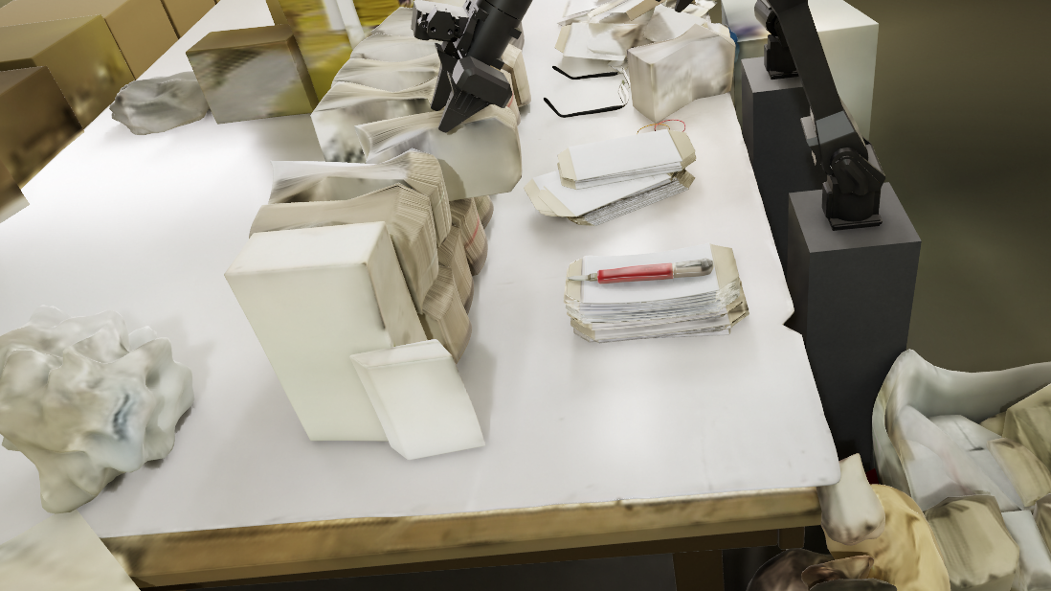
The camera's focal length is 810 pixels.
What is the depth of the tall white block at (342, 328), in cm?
77.9
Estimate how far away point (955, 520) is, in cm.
96.6
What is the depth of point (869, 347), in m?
1.131
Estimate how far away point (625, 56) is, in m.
1.524
